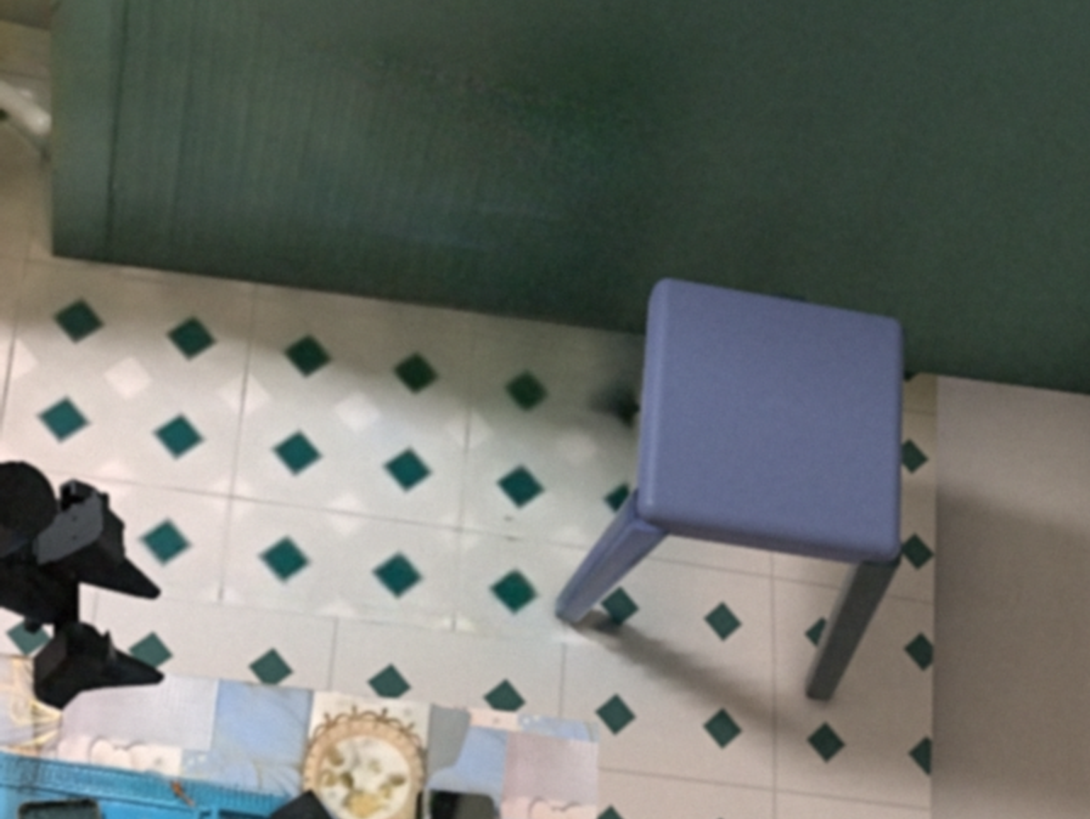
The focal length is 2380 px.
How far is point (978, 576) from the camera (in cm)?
331.4
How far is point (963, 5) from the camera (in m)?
2.715
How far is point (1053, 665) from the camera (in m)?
3.289
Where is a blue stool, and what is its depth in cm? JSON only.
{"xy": [822, 396], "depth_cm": 288.2}
